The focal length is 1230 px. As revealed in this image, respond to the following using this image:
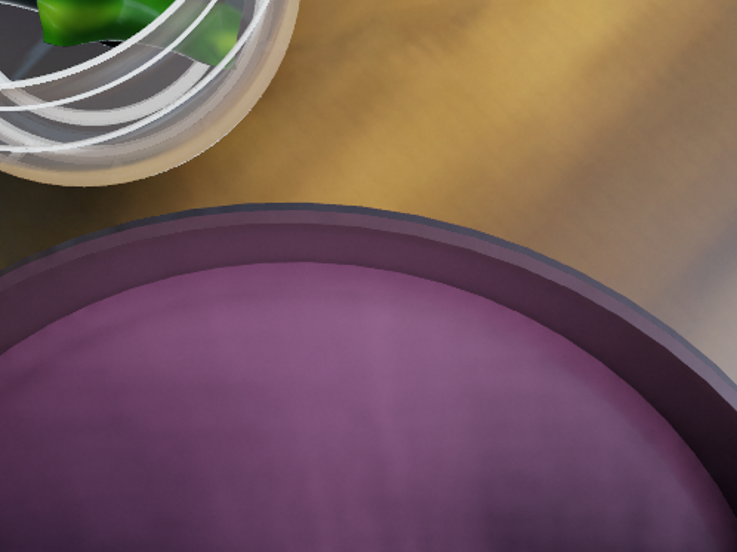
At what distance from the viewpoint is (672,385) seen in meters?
0.093

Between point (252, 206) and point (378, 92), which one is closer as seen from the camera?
point (252, 206)

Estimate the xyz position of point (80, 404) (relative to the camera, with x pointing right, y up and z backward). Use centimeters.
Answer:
(-2.4, -1.1, -10.1)

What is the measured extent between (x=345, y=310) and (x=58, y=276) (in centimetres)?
2.4

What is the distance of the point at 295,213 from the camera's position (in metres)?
0.086

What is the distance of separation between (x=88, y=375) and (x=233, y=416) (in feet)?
0.041

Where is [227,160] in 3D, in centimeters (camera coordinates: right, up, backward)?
(-3.1, 2.5, -26.5)

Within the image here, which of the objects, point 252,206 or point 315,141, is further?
point 315,141

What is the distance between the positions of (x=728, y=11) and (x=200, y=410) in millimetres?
205

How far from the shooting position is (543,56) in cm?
26.9

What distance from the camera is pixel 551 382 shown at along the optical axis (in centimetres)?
10.1

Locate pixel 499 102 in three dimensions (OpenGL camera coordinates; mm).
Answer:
(28, 38, -268)

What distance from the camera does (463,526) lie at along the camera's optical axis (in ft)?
0.334

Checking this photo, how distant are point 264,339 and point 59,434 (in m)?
0.019

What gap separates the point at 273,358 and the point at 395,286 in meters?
0.012

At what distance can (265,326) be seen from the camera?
100mm

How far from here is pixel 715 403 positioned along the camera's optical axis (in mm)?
89

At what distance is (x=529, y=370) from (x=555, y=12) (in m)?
0.183

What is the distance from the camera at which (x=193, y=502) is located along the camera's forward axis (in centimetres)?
10.1

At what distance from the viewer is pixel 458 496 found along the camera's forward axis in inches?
4.00
